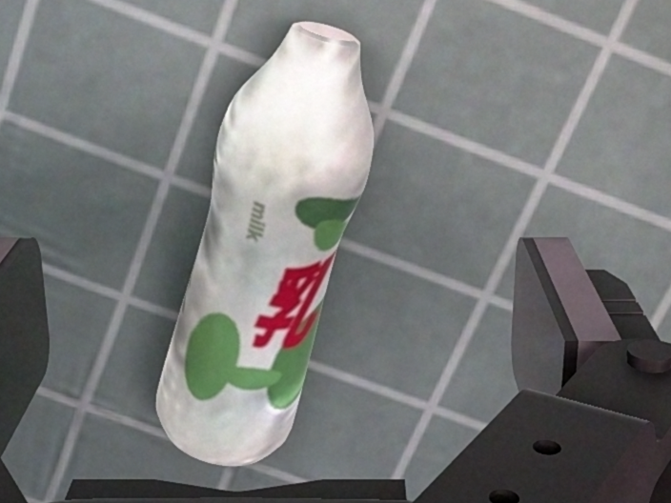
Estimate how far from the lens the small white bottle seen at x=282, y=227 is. 27.7 centimetres
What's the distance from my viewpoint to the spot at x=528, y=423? 10.3 centimetres
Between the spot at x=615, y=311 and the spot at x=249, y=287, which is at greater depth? the spot at x=249, y=287
